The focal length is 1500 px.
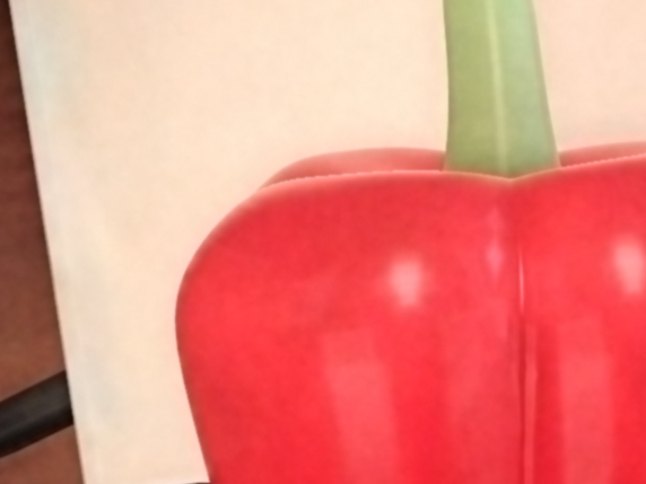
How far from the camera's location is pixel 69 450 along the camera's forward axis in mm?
276

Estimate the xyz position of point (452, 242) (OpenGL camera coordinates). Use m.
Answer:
(0.008, 0.000, -0.088)

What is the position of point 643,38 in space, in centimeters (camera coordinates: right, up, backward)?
(3.4, 2.1, -15.8)

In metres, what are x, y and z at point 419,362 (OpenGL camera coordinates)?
(0.006, -0.007, -0.087)

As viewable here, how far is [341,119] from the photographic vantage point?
0.538ft

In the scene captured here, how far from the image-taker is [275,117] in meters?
0.17

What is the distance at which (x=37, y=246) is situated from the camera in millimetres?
276

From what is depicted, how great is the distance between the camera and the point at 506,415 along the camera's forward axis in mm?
88

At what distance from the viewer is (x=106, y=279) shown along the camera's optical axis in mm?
169

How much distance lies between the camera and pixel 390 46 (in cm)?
16.3

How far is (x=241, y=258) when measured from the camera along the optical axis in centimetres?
9.3

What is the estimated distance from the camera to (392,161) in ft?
0.38
